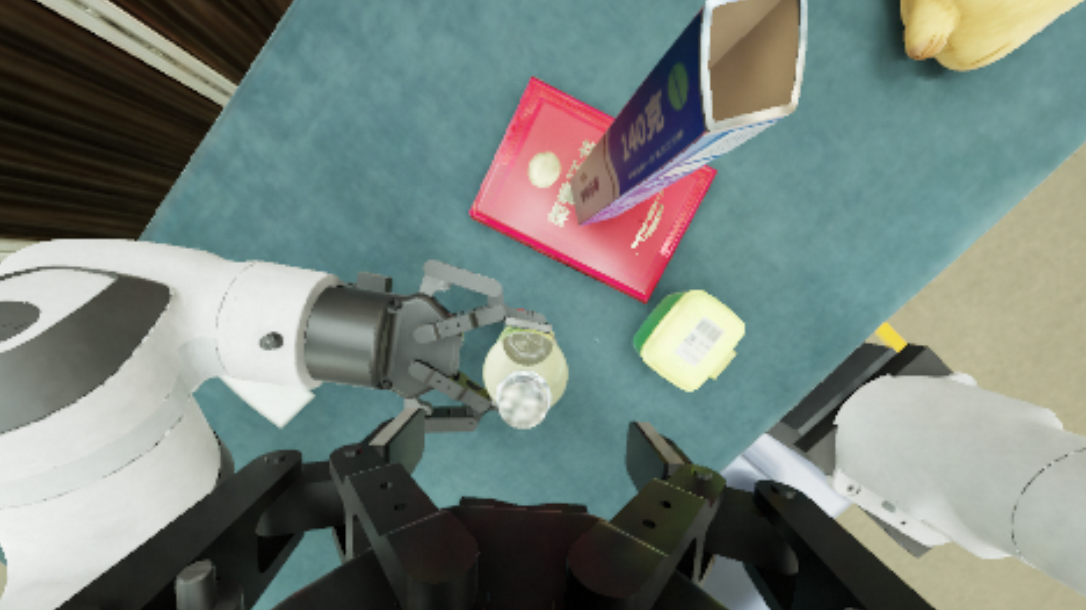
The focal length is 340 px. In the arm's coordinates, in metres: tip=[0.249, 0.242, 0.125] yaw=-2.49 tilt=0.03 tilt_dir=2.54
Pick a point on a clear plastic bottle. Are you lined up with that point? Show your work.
Clear plastic bottle: pixel (520, 351)
Going straight down, the gripper lands at: (525, 401)
Gap right in the picture ≈ -0.004 m
Gap up in the picture ≈ 0.018 m
Picture right, in the arm's axes = (cos(yaw), sin(yaw)) = (cos(-2.49), sin(-2.49)) = (-0.795, -0.606)
Picture up, in the arm's axes = (-sin(yaw), cos(yaw)) = (0.606, -0.795)
Move = gap right × picture right + gap up × picture up = -0.004 × (-0.795, -0.606) + 0.018 × (0.606, -0.795) = (0.014, -0.012) m
Goal = tip + move = (0.249, 0.242) + (0.014, -0.012) = (0.263, 0.230) m
Length of the move = √(0.014² + (-0.012)²) = 0.018 m
Lined up (within 0.02 m)? 0.018 < 0.02, so yes
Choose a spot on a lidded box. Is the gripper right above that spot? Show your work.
Lidded box: pixel (674, 342)
Going straight down, the gripper lands at: (525, 401)
Gap right in the picture ≈ 0.143 m
Gap up in the picture ≈ 0.012 m
Picture right, in the arm's axes = (cos(yaw), sin(yaw)) = (cos(-2.49), sin(-2.49)) = (-0.795, -0.606)
Picture up, in the arm's axes = (-sin(yaw), cos(yaw)) = (0.606, -0.795)
Move = gap right × picture right + gap up × picture up = 0.143 × (-0.795, -0.606) + 0.012 × (0.606, -0.795) = (-0.106, -0.096) m
Goal = tip + move = (0.249, 0.242) + (-0.106, -0.096) = (0.143, 0.146) m
Length of the move = √((-0.106)² + (-0.096)²) = 0.143 m
Lined up (within 0.02 m)? 0.143 ≥ 0.02, so no
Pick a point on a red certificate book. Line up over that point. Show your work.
Red certificate book: pixel (558, 124)
Going straight down, the gripper lands at: (525, 401)
Gap right in the picture ≈ 0.020 m
Gap up in the picture ≈ 0.225 m
Picture right, in the arm's axes = (cos(yaw), sin(yaw)) = (cos(-2.49), sin(-2.49)) = (-0.795, -0.606)
Picture up, in the arm's axes = (-sin(yaw), cos(yaw)) = (0.606, -0.795)
Move = gap right × picture right + gap up × picture up = 0.020 × (-0.795, -0.606) + 0.225 × (0.606, -0.795) = (0.120, -0.191) m
Goal = tip + move = (0.249, 0.242) + (0.120, -0.191) = (0.369, 0.051) m
Length of the move = √(0.120² + (-0.191)²) = 0.226 m
Lined up before the move (within 0.02 m)? 0.226 ≥ 0.02, so no
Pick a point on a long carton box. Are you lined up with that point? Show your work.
Long carton box: pixel (720, 66)
Going straight down, the gripper lands at: (525, 401)
Gap right in the picture ≈ 0.098 m
Gap up in the picture ≈ 0.187 m
Picture right, in the arm's axes = (cos(yaw), sin(yaw)) = (cos(-2.49), sin(-2.49)) = (-0.795, -0.606)
Picture up, in the arm's axes = (-sin(yaw), cos(yaw)) = (0.606, -0.795)
Move = gap right × picture right + gap up × picture up = 0.098 × (-0.795, -0.606) + 0.187 × (0.606, -0.795) = (0.035, -0.208) m
Goal = tip + move = (0.249, 0.242) + (0.035, -0.208) = (0.284, 0.034) m
Length of the move = √(0.035² + (-0.208)²) = 0.211 m
Lined up (within 0.02 m)? 0.211 ≥ 0.02, so no
